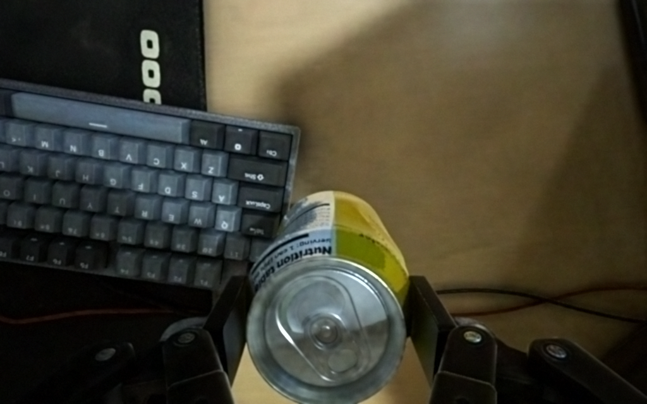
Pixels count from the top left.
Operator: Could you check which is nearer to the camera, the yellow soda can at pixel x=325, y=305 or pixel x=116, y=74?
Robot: The yellow soda can at pixel x=325, y=305 and pixel x=116, y=74 differ in depth, and the closer of them is the yellow soda can at pixel x=325, y=305.
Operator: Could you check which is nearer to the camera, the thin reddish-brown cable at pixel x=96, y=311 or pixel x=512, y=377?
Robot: The thin reddish-brown cable at pixel x=96, y=311 and pixel x=512, y=377 differ in depth, and the closer of them is pixel x=512, y=377.
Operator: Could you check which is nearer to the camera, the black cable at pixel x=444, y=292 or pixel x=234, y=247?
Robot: The black cable at pixel x=444, y=292 and pixel x=234, y=247 differ in depth, and the closer of them is pixel x=234, y=247.
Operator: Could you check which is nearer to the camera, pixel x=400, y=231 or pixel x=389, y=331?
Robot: Pixel x=400, y=231 and pixel x=389, y=331 differ in depth, and the closer of them is pixel x=389, y=331.
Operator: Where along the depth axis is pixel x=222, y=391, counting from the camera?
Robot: The camera sees pixel x=222, y=391 at a depth of 6.9 cm.
